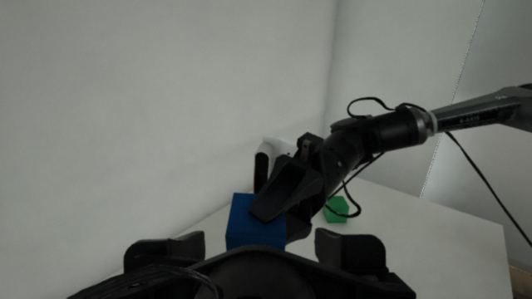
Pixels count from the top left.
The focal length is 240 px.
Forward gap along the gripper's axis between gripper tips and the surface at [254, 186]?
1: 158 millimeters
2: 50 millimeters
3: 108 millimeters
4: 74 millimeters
1
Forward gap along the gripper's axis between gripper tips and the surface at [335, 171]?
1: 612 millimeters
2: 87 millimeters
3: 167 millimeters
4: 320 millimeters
2
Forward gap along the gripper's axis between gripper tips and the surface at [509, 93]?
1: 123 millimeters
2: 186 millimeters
1
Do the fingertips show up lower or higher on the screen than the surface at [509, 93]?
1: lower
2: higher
1
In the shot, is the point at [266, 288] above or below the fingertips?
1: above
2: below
2
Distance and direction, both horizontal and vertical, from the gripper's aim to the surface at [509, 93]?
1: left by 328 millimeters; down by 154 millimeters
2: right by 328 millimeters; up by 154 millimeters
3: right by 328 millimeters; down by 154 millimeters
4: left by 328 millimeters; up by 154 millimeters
2
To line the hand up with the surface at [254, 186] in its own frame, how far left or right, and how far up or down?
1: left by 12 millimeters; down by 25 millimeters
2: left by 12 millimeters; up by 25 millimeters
2
